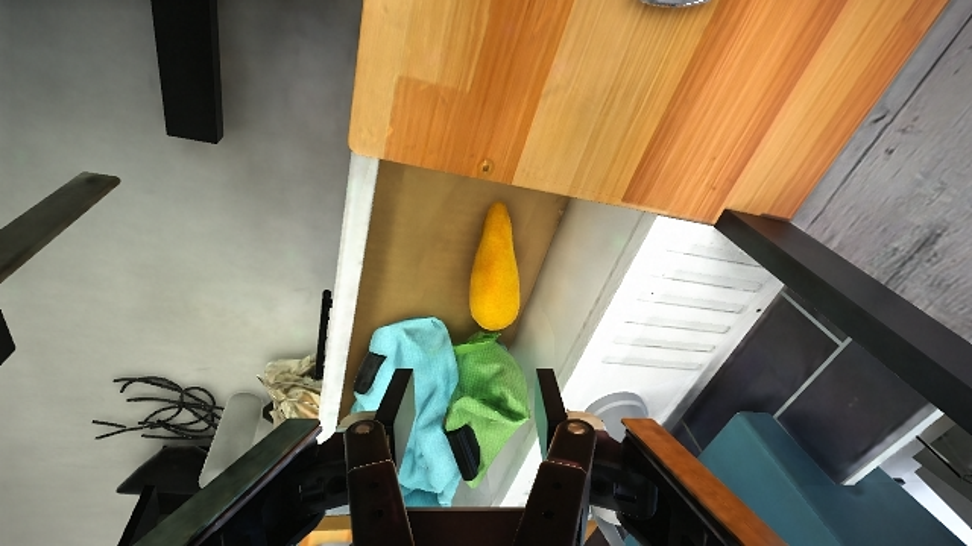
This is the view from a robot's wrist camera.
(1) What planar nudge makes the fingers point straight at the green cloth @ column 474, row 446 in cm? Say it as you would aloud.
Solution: left zero centimetres and down thirteen centimetres
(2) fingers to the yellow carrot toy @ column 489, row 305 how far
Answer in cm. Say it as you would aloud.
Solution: sixteen centimetres
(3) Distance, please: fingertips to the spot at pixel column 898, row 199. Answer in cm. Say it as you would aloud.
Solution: twenty-two centimetres
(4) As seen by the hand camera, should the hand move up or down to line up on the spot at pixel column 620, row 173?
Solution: up
